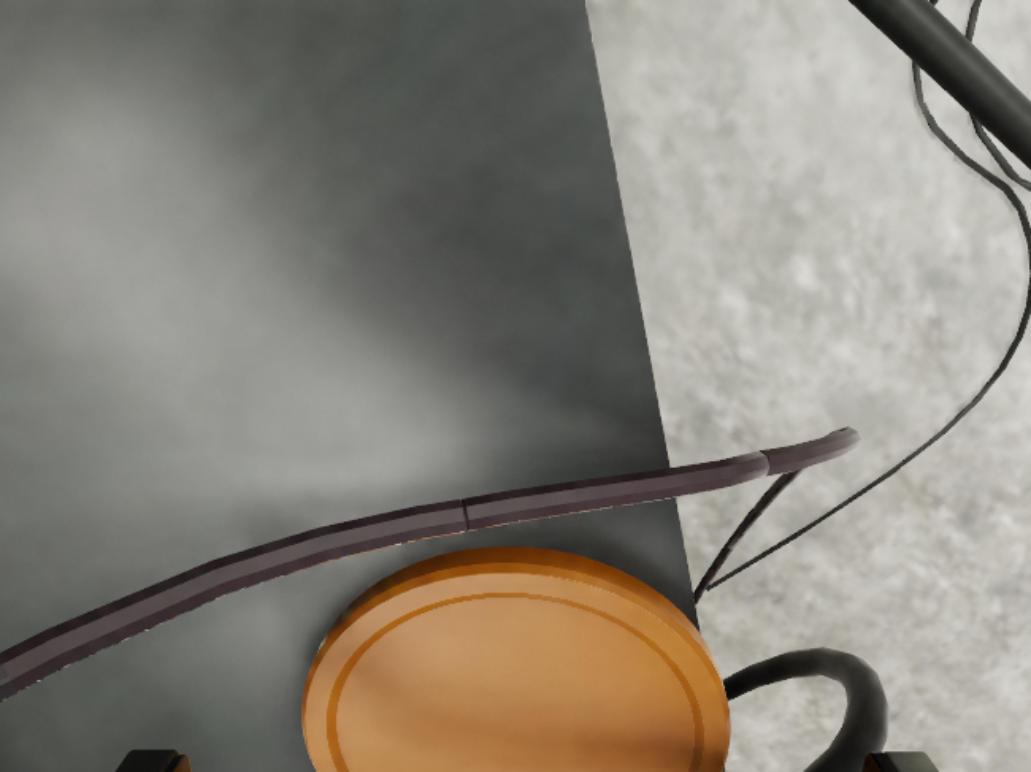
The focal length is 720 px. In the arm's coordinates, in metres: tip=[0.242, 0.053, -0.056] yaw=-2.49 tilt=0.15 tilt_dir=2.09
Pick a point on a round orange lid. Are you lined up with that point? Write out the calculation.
Round orange lid: pixel (432, 669)
Where the gripper would land: (532, 711)
Offset right in the image ≈ -0.015 m
Offset up in the image ≈ 0.008 m
Image right, in the arm's axes = (cos(yaw), sin(yaw)) = (cos(-2.49), sin(-2.49)) = (-0.795, -0.606)
Image up, in the arm's axes = (-sin(yaw), cos(yaw)) = (0.606, -0.795)
Move = offset right × image right + offset up × image up = -0.015 × (-0.795, -0.606) + 0.008 × (0.606, -0.795) = (0.017, 0.003) m
New position = tip + move = (0.242, 0.053) + (0.017, 0.003) = (0.259, 0.056) m
Distance to move = √(0.017² + 0.003²) = 0.017 m
Lined up (within 0.02 m)? 0.017 < 0.02, so yes
